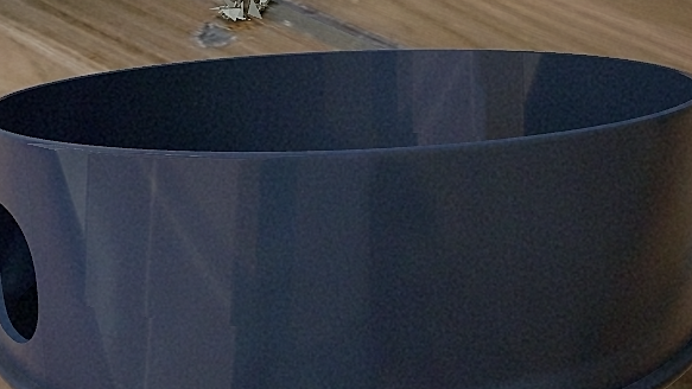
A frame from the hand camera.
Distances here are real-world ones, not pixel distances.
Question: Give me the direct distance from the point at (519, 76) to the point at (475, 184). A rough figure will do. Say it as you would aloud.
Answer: thirteen centimetres

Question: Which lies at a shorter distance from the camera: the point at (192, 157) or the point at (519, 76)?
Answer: the point at (192, 157)

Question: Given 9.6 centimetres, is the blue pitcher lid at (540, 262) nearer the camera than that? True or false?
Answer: false

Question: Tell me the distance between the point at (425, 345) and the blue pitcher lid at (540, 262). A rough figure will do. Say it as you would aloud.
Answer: two centimetres

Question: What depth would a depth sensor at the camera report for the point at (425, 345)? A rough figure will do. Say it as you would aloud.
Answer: thirteen centimetres

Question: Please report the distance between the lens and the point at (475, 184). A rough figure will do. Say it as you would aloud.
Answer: twelve centimetres

